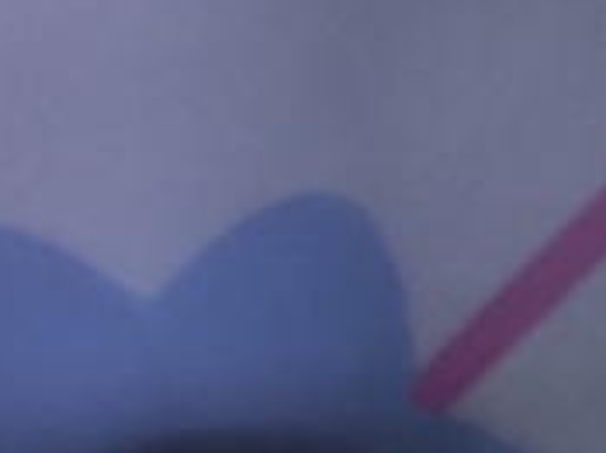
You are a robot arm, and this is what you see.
If I'm looking through this camera, how far away is the spot at [334, 437] in inches? Format: JSON Answer: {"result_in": 4.7}
Where along the depth axis is the spot at [289, 219], counting from the camera in inches? Format: JSON Answer: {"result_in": 4.5}
Can you estimate how far the spot at [46, 409] is from the spot at [289, 219] in inches? Format: JSON Answer: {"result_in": 1.4}
